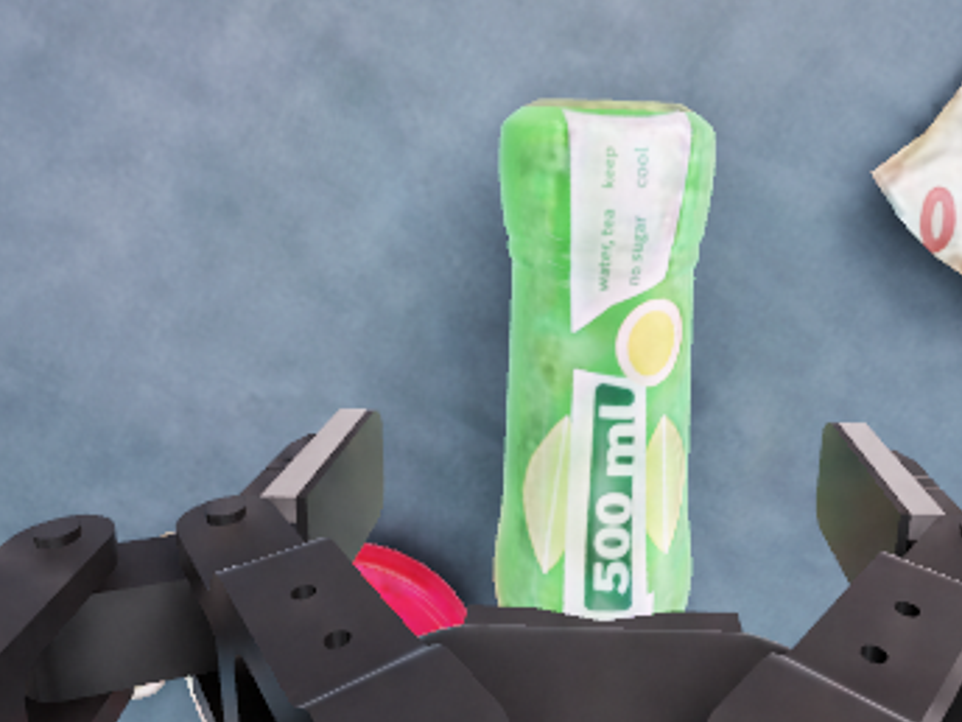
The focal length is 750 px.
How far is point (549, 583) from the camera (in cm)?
21.9
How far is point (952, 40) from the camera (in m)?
0.24
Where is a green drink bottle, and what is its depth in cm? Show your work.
Location: (583, 421)
Opposite edges: (509, 358), (690, 361)
Apparent span = sqrt((690 - 509)**2 + (361 - 358)**2) = 181 px
Actual span ~ 5.3 cm
Distance from the camera = focal length * actual span / apparent span = 750 * 5.3 / 181 = 22.0 cm
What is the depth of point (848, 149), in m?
0.25
